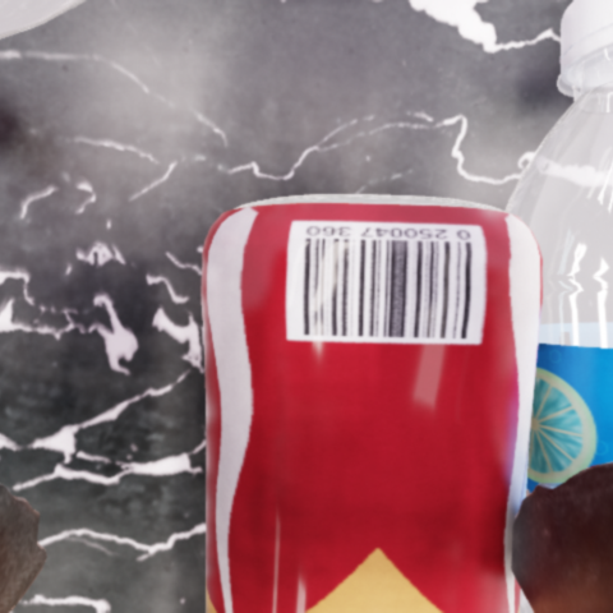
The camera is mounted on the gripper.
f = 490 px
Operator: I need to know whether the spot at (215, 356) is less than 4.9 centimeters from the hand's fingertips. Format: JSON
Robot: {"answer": true}
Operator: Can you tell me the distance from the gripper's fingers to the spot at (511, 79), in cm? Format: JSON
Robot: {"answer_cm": 13.0}
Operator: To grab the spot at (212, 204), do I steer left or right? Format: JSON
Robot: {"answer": "left"}
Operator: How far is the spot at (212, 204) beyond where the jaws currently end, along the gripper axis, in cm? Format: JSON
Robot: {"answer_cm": 6.9}
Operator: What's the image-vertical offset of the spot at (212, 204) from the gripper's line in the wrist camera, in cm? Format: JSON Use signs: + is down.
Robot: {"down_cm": -4.6}
